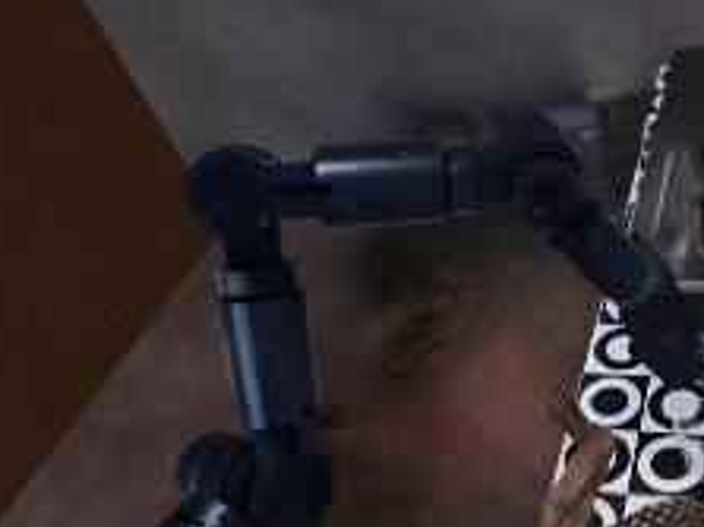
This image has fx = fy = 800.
The bent brown roll near (566, 497) is less than 2100 millimeters from camera, true?
[1] No
[2] Yes
=> 2
How far does the camera sit from the surface at (538, 140)?
[1] 1222 millimeters
[2] 701 millimeters
=> 2
Which sits closer to the camera, the surface at (216, 474) or the surface at (664, 143), in this frame?
[1] the surface at (216, 474)
[2] the surface at (664, 143)
=> 1
For this photo, is the surface at (266, 515) or the surface at (424, 190) closer to the camera?
[1] the surface at (266, 515)
[2] the surface at (424, 190)
=> 2
